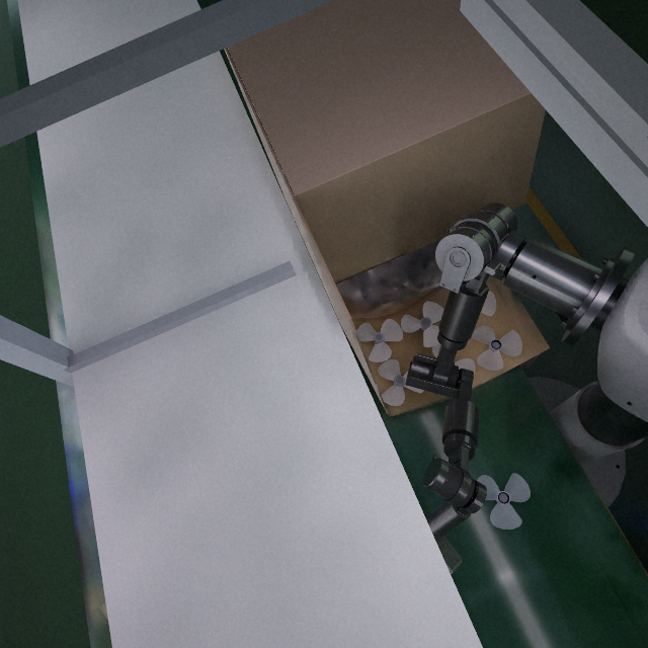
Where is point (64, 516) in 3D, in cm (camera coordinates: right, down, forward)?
(-118.0, 87.7, 210.4)

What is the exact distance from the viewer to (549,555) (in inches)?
41.97

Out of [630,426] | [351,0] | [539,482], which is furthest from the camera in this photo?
[539,482]

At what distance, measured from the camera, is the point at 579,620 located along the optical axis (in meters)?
1.011

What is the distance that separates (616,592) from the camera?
1018 mm

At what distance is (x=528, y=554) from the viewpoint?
107.4 cm

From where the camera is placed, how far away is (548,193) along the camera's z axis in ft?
7.515

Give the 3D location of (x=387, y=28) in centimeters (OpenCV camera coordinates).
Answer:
(12.7, -59.3, 92.9)

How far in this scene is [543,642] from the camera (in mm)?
1008

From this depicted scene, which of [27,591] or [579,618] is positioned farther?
[27,591]

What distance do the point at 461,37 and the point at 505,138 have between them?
0.694 ft

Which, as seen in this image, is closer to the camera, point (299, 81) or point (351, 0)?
point (299, 81)

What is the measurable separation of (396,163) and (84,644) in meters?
2.208

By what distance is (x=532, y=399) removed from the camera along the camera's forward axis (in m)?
1.202

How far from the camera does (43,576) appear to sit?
6.624 ft

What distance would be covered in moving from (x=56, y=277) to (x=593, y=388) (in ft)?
5.539

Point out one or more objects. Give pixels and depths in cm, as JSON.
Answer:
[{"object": "white fan blade", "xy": [485, 359], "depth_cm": 124.5}]

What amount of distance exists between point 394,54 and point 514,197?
0.401m
